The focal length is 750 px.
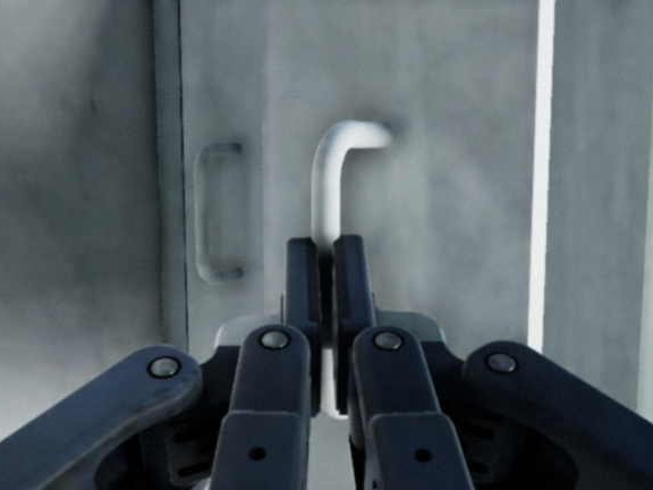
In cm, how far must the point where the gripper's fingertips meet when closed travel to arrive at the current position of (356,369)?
5.1

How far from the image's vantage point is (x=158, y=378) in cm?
12.0

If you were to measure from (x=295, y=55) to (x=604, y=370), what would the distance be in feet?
0.918

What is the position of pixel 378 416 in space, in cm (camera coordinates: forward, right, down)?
(10.8, 0.7, 2.5)

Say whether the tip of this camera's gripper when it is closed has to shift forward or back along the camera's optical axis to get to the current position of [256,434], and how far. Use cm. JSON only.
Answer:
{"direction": "back", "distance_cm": 7.0}

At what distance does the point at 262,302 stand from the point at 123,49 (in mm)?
150

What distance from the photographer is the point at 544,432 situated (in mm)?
116

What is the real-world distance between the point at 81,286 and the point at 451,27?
260 mm

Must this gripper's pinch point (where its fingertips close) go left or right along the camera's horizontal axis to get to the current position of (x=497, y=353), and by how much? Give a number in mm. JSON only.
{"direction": "right", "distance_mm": 29}

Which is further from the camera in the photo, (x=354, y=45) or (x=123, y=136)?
(x=123, y=136)

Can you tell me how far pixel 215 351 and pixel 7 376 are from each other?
24.4cm

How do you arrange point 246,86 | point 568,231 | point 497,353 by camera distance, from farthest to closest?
point 568,231 → point 246,86 → point 497,353

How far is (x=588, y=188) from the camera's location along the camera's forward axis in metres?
0.394

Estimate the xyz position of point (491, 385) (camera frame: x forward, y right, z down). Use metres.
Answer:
(0.120, 0.026, 0.022)

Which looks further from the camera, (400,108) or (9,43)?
(9,43)

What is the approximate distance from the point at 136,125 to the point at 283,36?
0.717ft

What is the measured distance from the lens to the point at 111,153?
1.258 ft

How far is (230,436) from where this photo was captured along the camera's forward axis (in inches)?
4.06

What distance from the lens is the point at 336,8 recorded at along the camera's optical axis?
189 millimetres

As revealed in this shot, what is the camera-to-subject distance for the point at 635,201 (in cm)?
38.2

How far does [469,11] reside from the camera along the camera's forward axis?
171 mm

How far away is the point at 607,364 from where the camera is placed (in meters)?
0.398

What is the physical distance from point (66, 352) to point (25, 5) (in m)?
0.166

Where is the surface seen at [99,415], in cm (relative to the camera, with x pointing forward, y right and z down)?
(11.3, -3.5, 2.6)

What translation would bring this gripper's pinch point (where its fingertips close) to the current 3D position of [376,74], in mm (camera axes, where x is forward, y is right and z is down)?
(11, 13, -48)

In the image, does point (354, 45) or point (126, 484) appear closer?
point (126, 484)

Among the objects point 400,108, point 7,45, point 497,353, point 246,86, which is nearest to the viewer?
point 497,353
